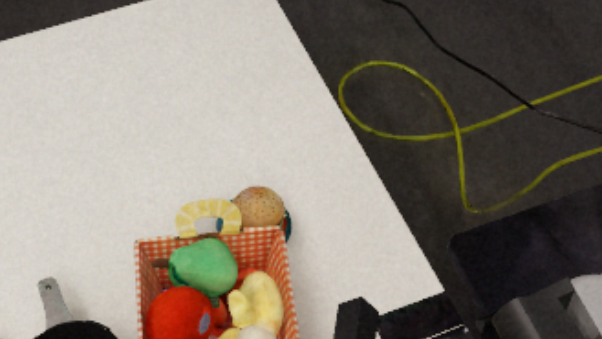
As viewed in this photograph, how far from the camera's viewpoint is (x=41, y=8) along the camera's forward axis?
8.279 feet

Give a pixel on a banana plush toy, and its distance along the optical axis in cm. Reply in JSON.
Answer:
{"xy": [268, 305], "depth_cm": 116.3}

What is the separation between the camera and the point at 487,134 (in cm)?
240.5

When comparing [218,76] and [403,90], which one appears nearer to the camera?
[218,76]

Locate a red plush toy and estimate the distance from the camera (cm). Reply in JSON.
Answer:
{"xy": [187, 306], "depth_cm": 114.8}

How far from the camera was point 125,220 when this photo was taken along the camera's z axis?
1.334 m

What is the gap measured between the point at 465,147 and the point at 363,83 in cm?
29.5

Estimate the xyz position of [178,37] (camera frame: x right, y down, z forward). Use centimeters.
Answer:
(-18.3, -19.7, 151.1)

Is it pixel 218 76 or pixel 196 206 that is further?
pixel 218 76

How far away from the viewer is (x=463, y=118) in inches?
95.55

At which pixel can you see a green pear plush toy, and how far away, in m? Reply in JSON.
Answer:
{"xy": [204, 264], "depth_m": 1.175}

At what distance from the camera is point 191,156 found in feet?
4.582

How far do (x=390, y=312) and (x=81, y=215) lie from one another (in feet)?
1.386

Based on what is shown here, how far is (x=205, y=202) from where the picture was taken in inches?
48.01

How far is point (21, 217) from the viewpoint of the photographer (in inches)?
52.21

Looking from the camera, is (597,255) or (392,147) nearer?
(597,255)

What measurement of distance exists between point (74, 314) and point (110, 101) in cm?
33.0

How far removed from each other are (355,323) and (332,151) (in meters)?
0.596

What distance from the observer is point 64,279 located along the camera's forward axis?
1.282 m

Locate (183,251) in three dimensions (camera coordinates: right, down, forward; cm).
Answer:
(-13.6, 9.6, 117.9)
